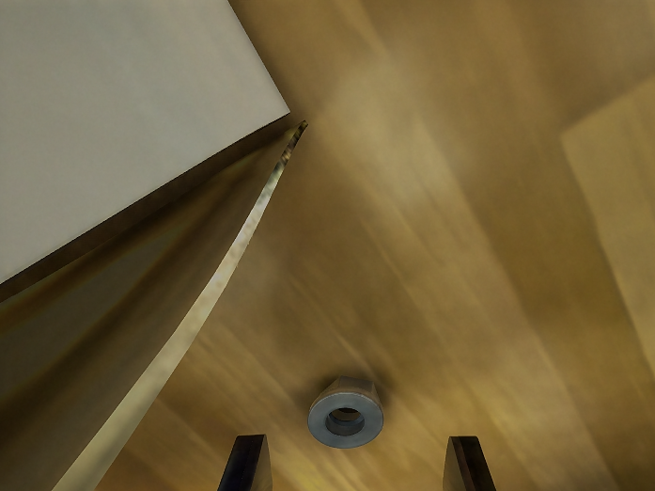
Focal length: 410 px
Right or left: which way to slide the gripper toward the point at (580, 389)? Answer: Right, judging by the image.
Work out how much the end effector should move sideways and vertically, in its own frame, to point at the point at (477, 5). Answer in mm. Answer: Move the gripper 27 mm right and 105 mm up.
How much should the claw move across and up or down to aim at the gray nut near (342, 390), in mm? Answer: Translate 5 mm left and 4 mm up.
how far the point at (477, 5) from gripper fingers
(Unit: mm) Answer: 112 mm.
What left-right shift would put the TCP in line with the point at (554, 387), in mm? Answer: My estimate is 66 mm right.
